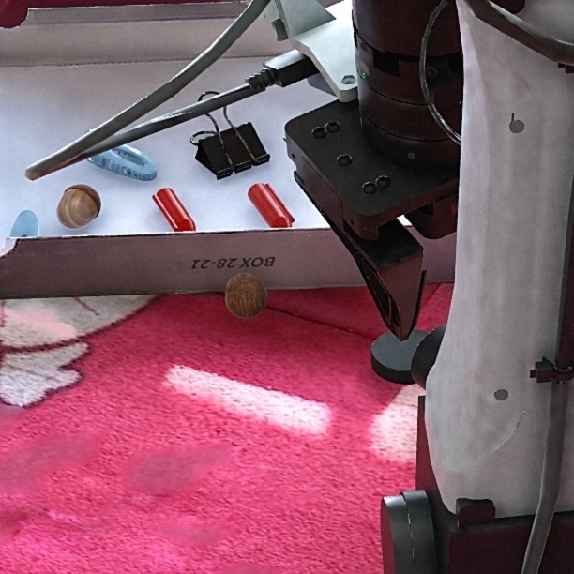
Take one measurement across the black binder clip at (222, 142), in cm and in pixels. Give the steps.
Actual size ≈ 3.0 cm
Edge pixels: (196, 153), (254, 131)
Apparent size = √((254 - 196)² + (153 - 131)²) = 62 px
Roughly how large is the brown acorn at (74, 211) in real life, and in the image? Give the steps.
Actual size ≈ 2.2 cm
Edge pixels: (65, 227), (91, 186)
Apparent size = √((91 - 65)² + (227 - 186)²) = 49 px
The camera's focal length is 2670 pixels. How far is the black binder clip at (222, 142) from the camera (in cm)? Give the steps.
Distance from the camera = focal length × actual size / apparent size = 2670 × 3.0 / 62 = 129.2 cm
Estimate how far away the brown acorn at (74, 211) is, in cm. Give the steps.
Distance from the camera = focal length × actual size / apparent size = 2670 × 2.2 / 49 = 119.9 cm
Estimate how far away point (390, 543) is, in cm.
84.0
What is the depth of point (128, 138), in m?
1.047
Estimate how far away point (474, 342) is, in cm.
77.8
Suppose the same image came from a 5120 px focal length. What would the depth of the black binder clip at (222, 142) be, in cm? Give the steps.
Distance from the camera = focal length × actual size / apparent size = 5120 × 3.0 / 62 = 247.7 cm
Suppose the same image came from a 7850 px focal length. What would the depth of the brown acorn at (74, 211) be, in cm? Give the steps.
Distance from the camera = focal length × actual size / apparent size = 7850 × 2.2 / 49 = 352.4 cm
